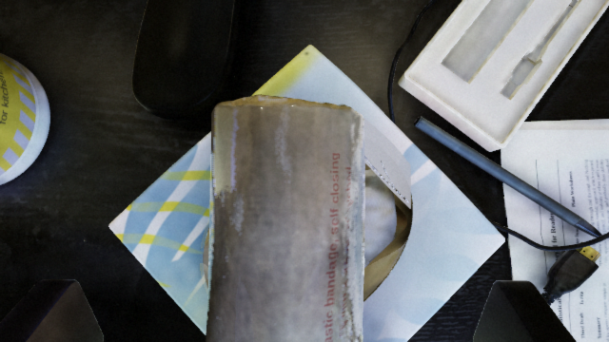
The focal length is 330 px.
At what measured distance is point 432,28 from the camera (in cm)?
27.4

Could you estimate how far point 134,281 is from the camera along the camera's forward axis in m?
0.253

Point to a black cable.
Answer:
(574,246)

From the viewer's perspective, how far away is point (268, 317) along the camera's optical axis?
0.083 m

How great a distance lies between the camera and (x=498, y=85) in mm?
253

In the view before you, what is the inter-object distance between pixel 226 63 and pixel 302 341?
0.191m

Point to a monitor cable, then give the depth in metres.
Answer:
[559, 274], 0.244 metres

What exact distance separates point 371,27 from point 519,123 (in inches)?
5.34

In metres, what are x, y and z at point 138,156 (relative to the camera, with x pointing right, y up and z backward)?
(-0.131, 0.012, -0.262)

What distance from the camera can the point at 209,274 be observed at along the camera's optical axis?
0.097 metres

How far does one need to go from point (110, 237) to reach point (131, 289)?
0.043 meters

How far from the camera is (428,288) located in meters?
0.127

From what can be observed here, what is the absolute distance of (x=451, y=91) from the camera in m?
0.252

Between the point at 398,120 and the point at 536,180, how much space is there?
11.7 cm

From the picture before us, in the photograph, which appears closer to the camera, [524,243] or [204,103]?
[204,103]

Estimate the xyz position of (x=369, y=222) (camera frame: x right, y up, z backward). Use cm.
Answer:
(2.7, -2.2, -13.8)

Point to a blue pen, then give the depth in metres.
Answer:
(466, 150), 0.254 metres

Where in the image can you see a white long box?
(485, 58)

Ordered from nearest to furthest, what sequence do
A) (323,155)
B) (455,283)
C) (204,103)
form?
(323,155) → (455,283) → (204,103)

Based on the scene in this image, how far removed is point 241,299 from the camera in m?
0.085

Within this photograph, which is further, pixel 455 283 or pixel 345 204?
pixel 455 283
